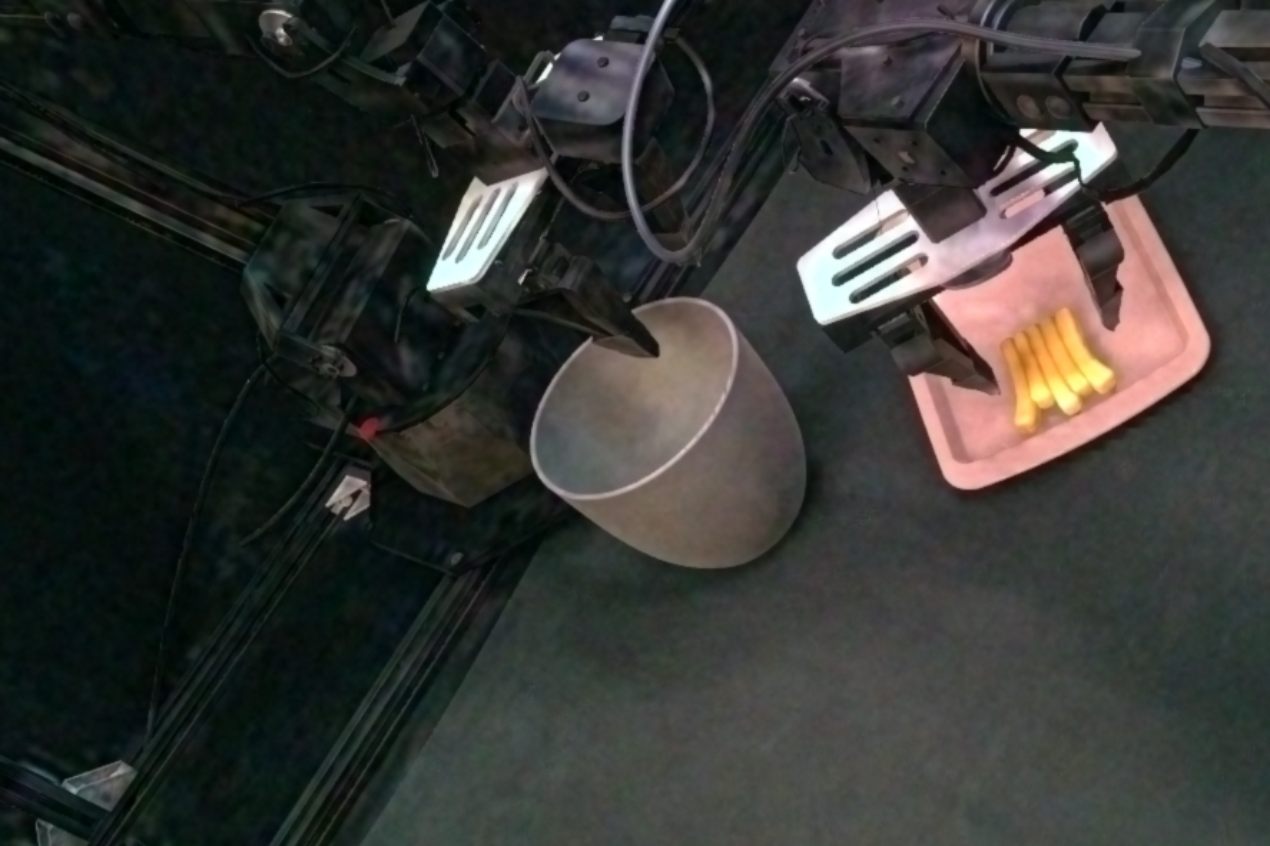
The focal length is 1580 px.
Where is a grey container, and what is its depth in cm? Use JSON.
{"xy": [713, 471], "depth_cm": 75.9}
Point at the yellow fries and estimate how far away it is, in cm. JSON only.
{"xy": [1035, 372], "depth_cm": 79.7}
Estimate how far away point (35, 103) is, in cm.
84.4
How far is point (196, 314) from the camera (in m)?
1.074
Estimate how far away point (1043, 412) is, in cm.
79.6
